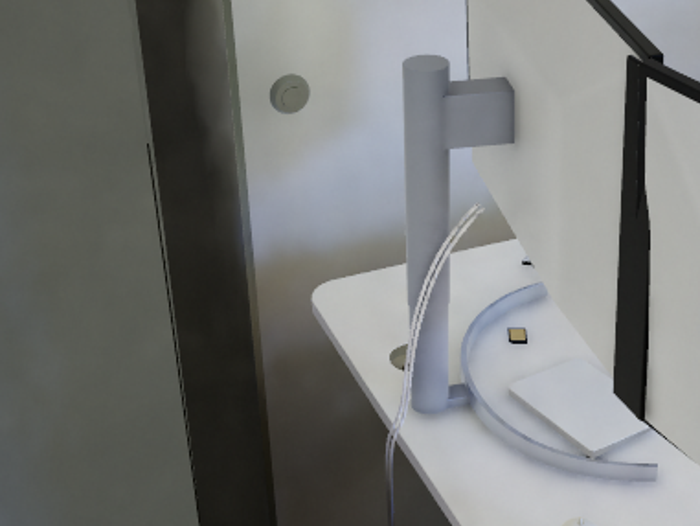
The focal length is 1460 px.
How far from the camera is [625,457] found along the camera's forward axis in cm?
161.7

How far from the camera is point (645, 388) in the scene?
1324mm

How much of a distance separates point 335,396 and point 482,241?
1.117 ft

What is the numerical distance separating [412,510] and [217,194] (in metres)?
0.738

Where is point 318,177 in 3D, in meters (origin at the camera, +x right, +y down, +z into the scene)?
(-0.045, -0.124, 2.123)

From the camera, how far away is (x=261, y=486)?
2.358 metres

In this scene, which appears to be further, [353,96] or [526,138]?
[353,96]

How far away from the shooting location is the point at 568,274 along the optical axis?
1.428 meters

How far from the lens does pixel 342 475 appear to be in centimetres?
241.0

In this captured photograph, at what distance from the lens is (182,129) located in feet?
6.594

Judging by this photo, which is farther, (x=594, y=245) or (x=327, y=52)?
(x=327, y=52)

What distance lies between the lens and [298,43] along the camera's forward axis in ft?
6.598

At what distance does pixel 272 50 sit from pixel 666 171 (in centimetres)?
92.7

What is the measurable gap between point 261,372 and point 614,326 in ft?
3.180

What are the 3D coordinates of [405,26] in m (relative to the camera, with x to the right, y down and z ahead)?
(0.078, -0.331, 2.055)

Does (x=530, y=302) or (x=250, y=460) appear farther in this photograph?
(x=250, y=460)

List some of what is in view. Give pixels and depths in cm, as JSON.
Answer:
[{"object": "white flat trackpad", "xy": [590, 396], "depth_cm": 170.5}]

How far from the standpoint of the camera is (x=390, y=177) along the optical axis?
2.165 metres
